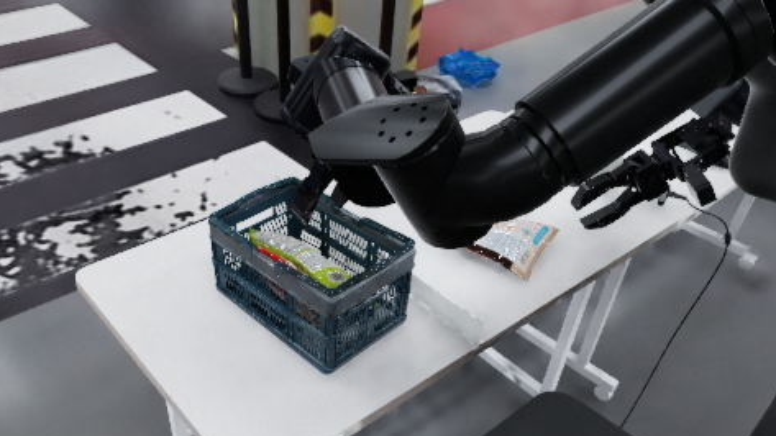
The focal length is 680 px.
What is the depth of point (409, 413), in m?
1.993
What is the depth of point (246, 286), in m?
1.148
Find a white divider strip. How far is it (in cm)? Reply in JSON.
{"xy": [471, 328], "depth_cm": 114.5}
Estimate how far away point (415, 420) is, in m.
1.975
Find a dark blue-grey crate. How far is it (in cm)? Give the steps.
Position in the image: (246, 287)
Edges: (235, 201), (395, 328)
Size in pixels = sqrt((395 - 235)^2 + (328 - 201)^2) = 204 px
True size ≈ 35.3 cm
Depth = focal length * true size / size in pixels = 680 * 35.3 / 204 = 117.7 cm
